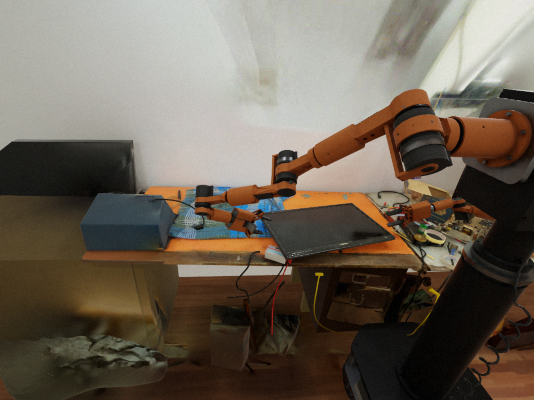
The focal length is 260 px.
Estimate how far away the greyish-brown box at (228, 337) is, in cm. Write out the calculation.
True size: about 32.6 cm
Opposite edges: (226, 368), (232, 306)
Size in the image = sqrt((232 - 226)^2 + (368 - 306)^2) = 62 px
Depth = focal length * true size / size in the image = 260 * 32.6 / 62 = 136.7 cm
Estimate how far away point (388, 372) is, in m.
1.049
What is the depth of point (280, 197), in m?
1.577
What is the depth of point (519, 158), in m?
0.524
